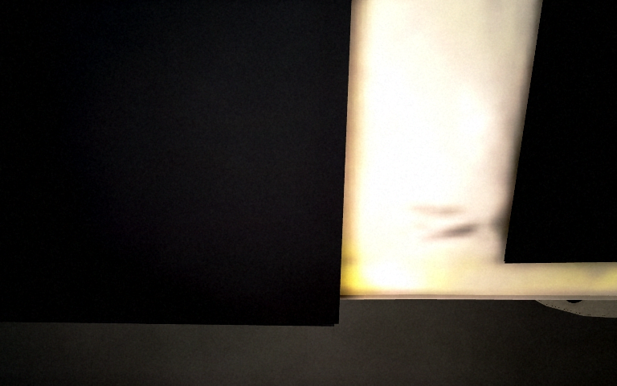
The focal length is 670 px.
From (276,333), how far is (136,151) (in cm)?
122.9

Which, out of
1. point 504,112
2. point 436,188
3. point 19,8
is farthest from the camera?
point 436,188

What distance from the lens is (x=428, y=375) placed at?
4.976 feet

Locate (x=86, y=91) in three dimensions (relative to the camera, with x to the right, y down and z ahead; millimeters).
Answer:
(-82, -38, 250)

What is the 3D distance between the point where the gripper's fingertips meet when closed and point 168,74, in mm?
166

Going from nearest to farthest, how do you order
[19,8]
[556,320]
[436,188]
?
[19,8] < [436,188] < [556,320]

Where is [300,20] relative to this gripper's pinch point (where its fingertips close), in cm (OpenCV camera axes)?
(-0.7, -3.9, 14.2)

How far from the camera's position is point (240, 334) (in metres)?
1.46

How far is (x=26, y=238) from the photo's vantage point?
0.29m

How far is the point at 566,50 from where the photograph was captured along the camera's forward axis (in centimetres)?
24.1

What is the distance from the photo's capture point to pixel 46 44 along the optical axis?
0.788 ft

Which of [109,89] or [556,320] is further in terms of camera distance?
[556,320]

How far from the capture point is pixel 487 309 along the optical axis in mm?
1396

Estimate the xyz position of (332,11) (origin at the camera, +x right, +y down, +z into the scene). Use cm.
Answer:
(0.8, -6.2, 23.1)

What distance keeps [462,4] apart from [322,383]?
1398 millimetres

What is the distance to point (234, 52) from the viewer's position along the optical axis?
0.788 ft

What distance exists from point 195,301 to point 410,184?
0.11 m

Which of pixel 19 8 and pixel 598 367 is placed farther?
pixel 598 367

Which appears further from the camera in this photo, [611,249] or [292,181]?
[611,249]

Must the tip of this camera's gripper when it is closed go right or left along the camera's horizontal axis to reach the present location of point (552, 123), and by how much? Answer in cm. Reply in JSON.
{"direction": "right", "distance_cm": 8.9}

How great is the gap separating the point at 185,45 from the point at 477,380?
4.700ft

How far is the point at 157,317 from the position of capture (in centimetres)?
31.6

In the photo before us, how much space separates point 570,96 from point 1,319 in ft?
0.89

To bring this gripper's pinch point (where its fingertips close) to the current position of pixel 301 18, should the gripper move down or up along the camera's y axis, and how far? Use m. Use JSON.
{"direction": "up", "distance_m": 0.039}

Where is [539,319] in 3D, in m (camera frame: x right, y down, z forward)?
(0.483, 0.264, 1.409)

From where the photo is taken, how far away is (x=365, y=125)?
0.862ft

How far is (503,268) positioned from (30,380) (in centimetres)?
151.0
